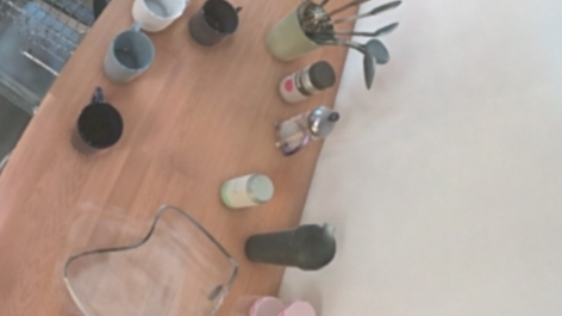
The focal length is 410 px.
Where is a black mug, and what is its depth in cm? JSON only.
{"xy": [224, 23], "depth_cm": 96.6}
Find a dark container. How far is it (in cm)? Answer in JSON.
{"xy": [311, 253], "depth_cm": 73.0}
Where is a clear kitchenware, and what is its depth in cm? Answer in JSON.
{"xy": [178, 284], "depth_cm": 71.3}
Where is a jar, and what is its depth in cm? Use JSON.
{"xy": [291, 86], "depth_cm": 102.9}
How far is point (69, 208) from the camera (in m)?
0.690
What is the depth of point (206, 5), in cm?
91.7
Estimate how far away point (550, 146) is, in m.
0.579
